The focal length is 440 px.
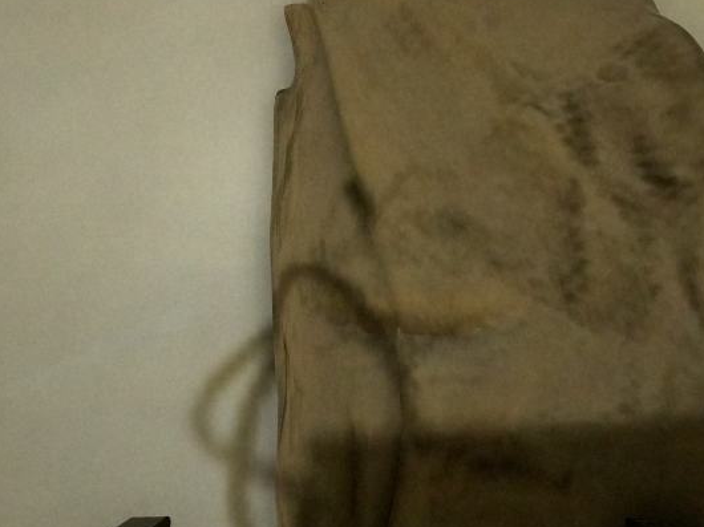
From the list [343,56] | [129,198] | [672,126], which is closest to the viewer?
[672,126]

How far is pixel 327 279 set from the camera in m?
0.117

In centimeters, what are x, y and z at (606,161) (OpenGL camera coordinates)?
(6.3, 2.5, -10.7)

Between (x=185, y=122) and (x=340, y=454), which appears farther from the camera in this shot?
(x=185, y=122)

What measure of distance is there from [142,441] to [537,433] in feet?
0.369

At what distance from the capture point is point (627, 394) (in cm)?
9.5

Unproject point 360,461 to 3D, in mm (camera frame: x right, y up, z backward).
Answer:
(2, -49, -108)

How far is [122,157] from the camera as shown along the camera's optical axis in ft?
0.500

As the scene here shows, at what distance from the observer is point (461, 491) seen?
96 millimetres

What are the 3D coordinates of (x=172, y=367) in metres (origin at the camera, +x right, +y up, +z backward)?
(-0.055, -0.032, -0.138)

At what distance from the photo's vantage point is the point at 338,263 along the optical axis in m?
0.118

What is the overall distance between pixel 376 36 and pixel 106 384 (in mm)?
130

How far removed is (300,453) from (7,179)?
0.438 feet

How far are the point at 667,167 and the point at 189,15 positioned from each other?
157mm

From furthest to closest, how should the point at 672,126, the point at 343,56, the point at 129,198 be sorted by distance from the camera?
the point at 129,198, the point at 343,56, the point at 672,126

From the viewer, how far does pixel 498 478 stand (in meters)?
0.098

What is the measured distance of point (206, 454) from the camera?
0.133 meters

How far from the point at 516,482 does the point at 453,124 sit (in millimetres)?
90

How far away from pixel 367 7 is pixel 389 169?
0.049m

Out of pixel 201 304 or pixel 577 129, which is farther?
pixel 201 304

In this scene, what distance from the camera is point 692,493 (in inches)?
3.30

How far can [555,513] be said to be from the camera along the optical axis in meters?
0.092

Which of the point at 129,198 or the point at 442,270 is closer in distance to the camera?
the point at 442,270
